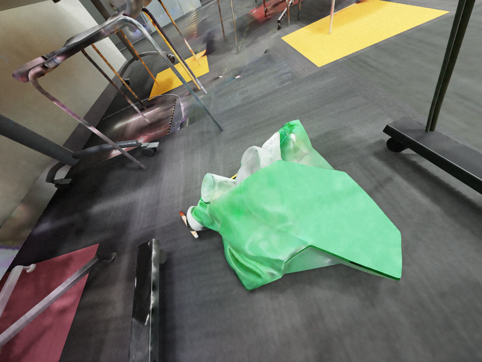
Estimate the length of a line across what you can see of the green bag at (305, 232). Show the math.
True span ≈ 38.2 cm
Edge pixels: (243, 286), (360, 186)
Span in pixels = sqrt((360 - 243)^2 + (286 - 186)^2) = 154 px
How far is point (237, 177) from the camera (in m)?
0.45
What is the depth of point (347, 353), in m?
0.28
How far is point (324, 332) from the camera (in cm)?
30.2
